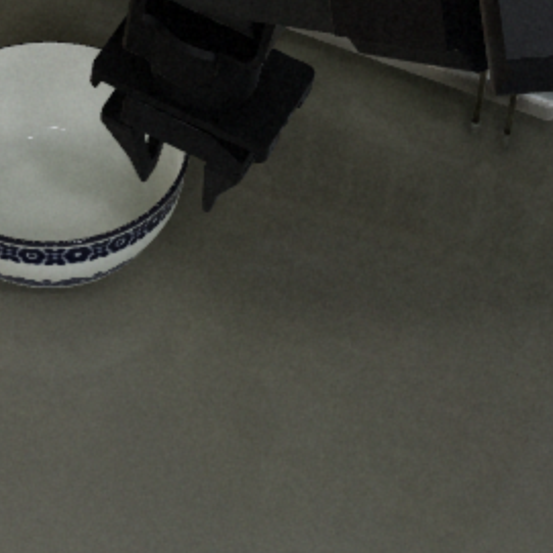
Could you estimate how far the spot at (72,474) is from the camera? Answer: Approx. 1.38 meters.
Now find how far the spot at (511,182) is from the spot at (456,529). Answer: Approx. 0.25 meters.
Does the gap between the lens and the spot at (511,182) exceed 4 meters? Answer: No.
